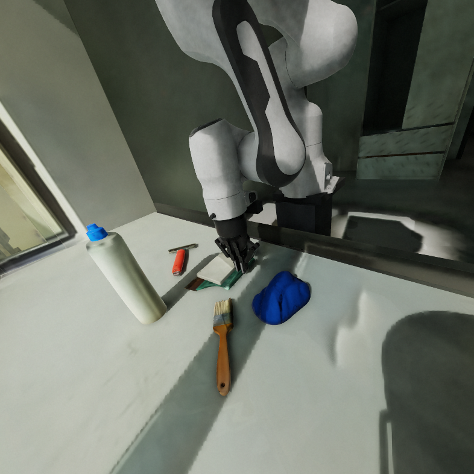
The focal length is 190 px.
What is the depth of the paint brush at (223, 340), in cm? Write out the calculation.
Physical size ≈ 17.7 cm
Edge pixels: (223, 300), (223, 395)
Apparent size = 395 - 300 = 95 px
Distance = focal length × physical size / apparent size = 190 × 17.7 / 95 = 35.4 cm
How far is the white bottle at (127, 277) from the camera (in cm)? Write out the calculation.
Physical size ≈ 24.3 cm
Edge pixels: (90, 224), (158, 319)
Apparent size = √((158 - 90)² + (319 - 224)²) = 117 px
Distance = focal length × physical size / apparent size = 190 × 24.3 / 117 = 39.5 cm
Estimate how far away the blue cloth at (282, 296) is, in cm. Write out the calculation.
Physical size ≈ 12.2 cm
Edge pixels: (260, 320), (300, 279)
Apparent size = √((300 - 260)² + (320 - 279)²) = 57 px
Distance = focal length × physical size / apparent size = 190 × 12.2 / 57 = 40.7 cm
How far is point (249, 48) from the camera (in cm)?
25.0
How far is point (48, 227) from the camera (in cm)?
89.2
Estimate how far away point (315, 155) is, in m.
0.530
